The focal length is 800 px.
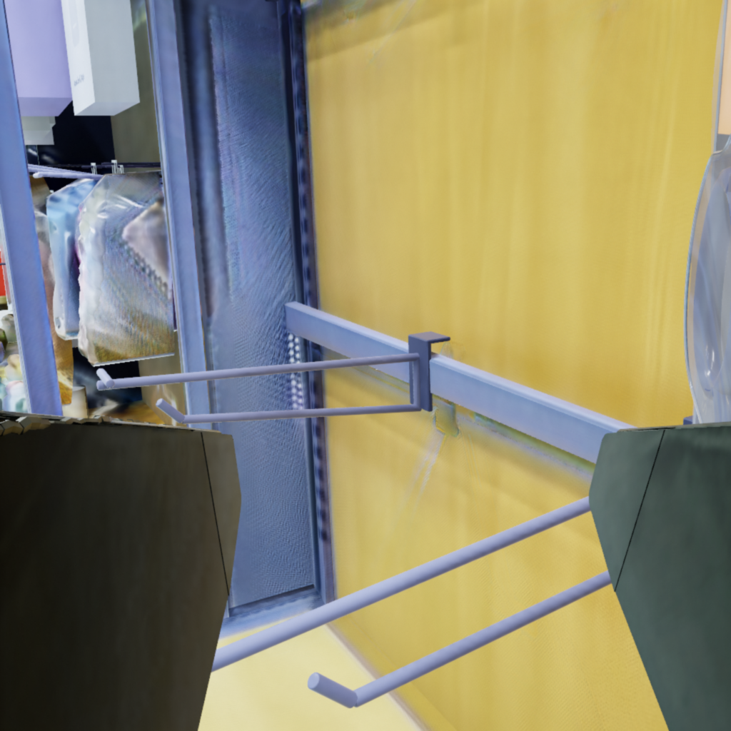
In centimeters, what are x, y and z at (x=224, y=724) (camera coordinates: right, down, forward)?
(-13.0, 33.0, 73.4)

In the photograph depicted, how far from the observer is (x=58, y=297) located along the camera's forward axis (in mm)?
967

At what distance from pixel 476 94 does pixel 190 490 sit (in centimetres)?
52.5

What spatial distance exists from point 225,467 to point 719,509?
5.2 centimetres

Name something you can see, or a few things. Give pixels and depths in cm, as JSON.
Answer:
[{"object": "metal display hook", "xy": [415, 344], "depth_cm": 60.0}, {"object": "hanging white box", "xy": [110, 67], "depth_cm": 81.2}, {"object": "hanging clear bag", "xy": [128, 242], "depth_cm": 84.3}]

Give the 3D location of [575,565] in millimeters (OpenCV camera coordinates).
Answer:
(140, 133, 531)

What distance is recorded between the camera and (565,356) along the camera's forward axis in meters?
0.510

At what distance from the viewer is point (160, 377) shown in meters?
0.499

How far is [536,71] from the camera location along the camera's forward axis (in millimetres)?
494

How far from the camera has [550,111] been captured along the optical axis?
19.25 inches

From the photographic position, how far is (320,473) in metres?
0.888

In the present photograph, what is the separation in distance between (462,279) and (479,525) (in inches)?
7.64

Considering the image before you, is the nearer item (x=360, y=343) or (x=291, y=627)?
(x=291, y=627)

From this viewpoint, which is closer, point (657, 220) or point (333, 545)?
point (657, 220)

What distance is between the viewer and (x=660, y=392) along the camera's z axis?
44.3 cm

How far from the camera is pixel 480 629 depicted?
0.652m

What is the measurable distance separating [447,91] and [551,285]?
175mm

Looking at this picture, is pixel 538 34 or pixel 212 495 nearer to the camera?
pixel 212 495
